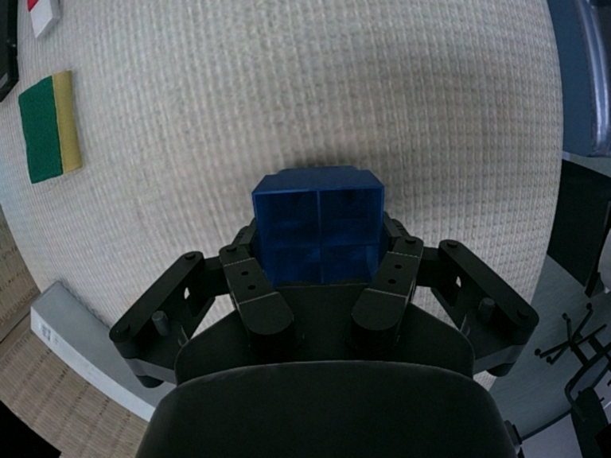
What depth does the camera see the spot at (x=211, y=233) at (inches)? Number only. 8.6
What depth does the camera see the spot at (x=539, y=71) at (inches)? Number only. 5.5
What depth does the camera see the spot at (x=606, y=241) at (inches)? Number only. 7.7
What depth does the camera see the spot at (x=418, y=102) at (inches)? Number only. 6.6
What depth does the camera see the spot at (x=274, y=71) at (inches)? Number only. 6.5
